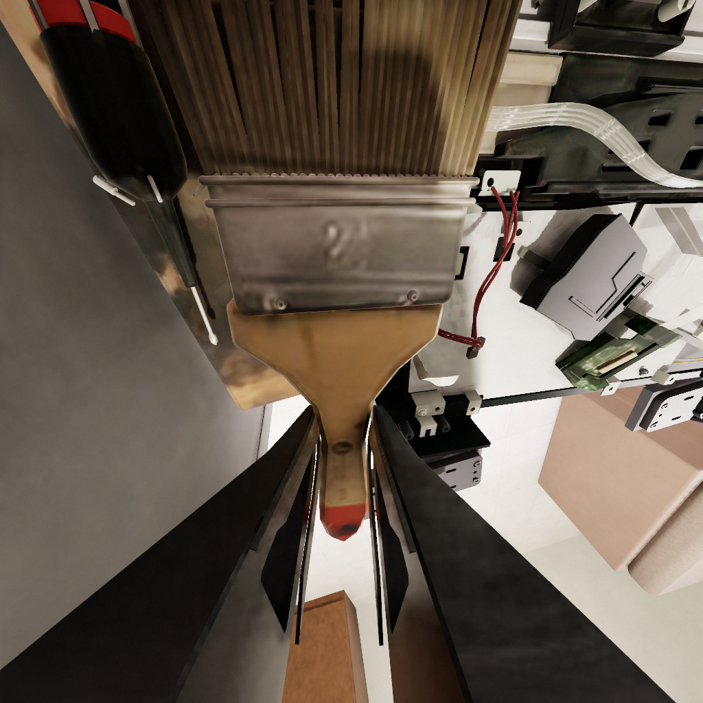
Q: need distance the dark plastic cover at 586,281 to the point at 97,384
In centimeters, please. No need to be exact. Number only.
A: 28
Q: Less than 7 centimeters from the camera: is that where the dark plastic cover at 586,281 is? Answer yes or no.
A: No.
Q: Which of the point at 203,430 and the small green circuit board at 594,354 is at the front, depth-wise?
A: small green circuit board at 594,354
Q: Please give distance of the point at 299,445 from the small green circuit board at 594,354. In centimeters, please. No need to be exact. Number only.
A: 21
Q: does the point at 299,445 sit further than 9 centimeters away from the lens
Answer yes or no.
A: No.
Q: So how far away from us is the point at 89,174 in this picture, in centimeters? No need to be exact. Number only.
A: 18
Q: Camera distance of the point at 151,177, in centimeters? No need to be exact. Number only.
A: 13
